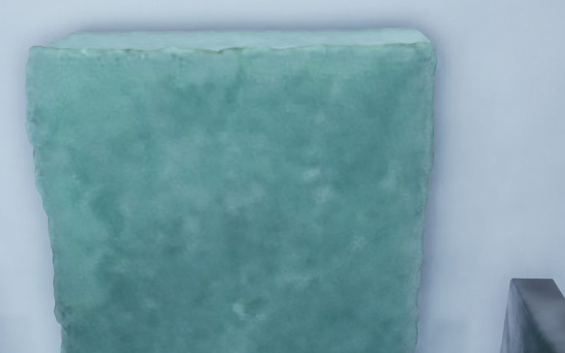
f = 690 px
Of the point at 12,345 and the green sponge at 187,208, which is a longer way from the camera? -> The point at 12,345
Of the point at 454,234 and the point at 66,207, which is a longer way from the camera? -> The point at 454,234
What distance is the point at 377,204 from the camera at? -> 0.109 metres
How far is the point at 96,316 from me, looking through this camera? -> 0.116 metres
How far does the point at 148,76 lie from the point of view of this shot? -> 0.100 metres
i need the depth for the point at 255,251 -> 0.112 metres
